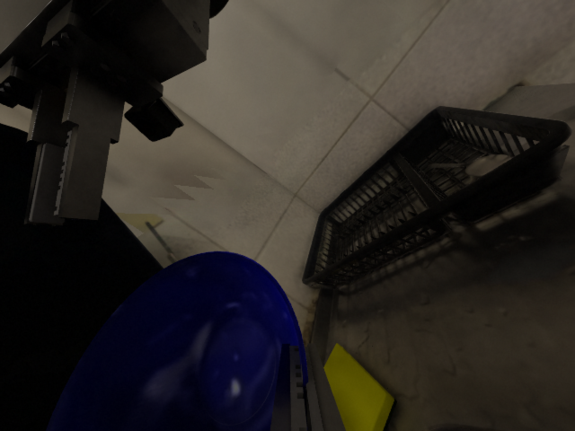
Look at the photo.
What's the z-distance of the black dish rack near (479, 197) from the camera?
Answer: About 217 mm
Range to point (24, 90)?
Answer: About 96 mm
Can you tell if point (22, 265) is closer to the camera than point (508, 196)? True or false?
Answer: True
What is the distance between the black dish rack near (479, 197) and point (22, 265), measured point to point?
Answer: About 507 mm
